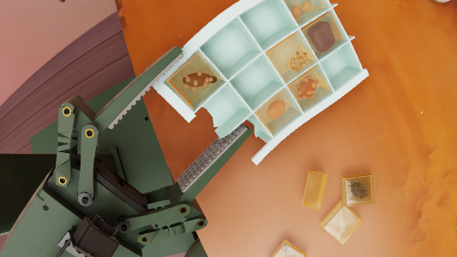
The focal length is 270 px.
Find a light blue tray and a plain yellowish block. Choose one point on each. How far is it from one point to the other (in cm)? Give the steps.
Light blue tray: pixel (252, 82), depth ≈ 21.1 cm
Plain yellowish block: pixel (310, 200), depth ≈ 22.0 cm
Offset in the image plane ≈ 11.1 cm
Depth offset = 22.0 − 21.1 = 0.9 cm
Distance = √(offset in the image plane² + depth offset²) = √(11.1² + 0.9²) = 11.1 cm
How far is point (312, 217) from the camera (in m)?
0.24
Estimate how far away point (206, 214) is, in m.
0.26
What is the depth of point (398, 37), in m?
0.24
